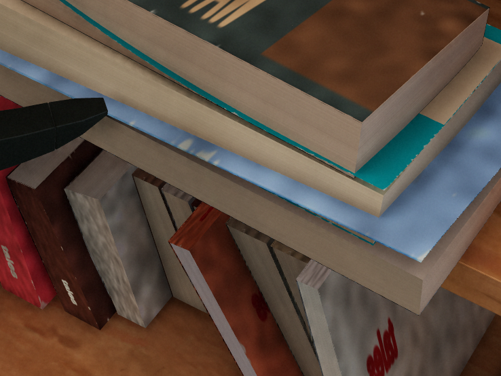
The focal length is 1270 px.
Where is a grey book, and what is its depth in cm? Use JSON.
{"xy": [115, 243], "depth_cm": 88.5}
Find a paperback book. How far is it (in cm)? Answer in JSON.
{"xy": [215, 126], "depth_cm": 52.5}
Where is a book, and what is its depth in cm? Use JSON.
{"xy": [452, 186], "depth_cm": 53.1}
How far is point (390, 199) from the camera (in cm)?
51.0
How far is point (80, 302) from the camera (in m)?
0.922
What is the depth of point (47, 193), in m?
0.864
